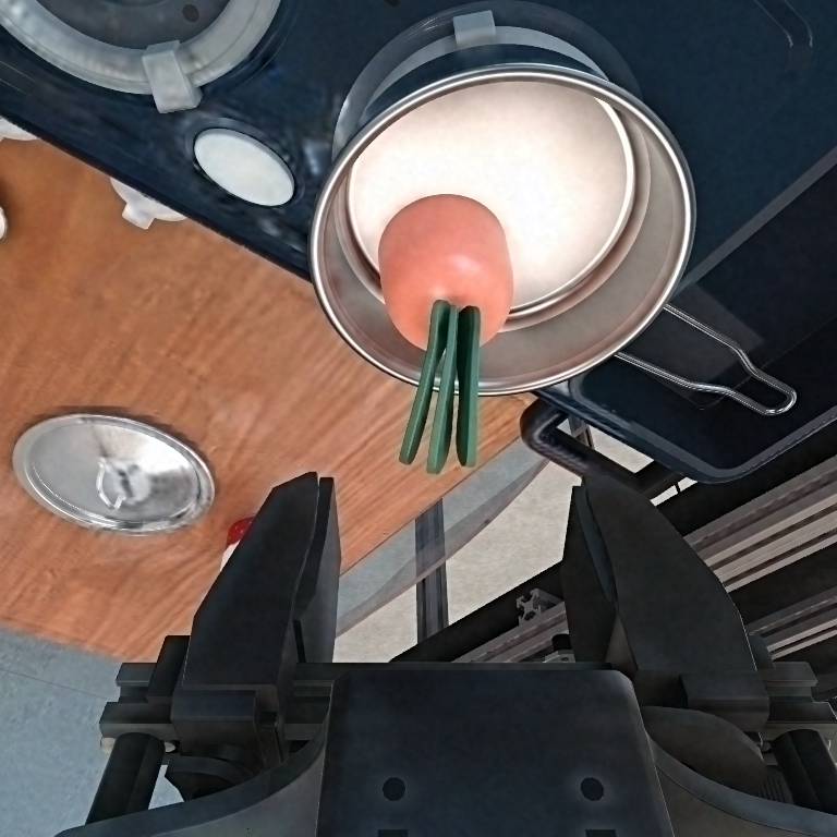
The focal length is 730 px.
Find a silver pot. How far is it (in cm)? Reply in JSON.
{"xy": [480, 118], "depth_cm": 19.0}
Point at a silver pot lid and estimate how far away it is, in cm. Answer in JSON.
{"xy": [88, 468], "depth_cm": 36.2}
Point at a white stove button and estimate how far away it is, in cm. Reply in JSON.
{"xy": [252, 179], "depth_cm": 21.0}
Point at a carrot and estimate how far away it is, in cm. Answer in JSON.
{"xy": [457, 249], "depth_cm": 18.6}
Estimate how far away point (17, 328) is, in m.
0.305
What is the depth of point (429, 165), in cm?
19.9
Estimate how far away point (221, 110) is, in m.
0.200
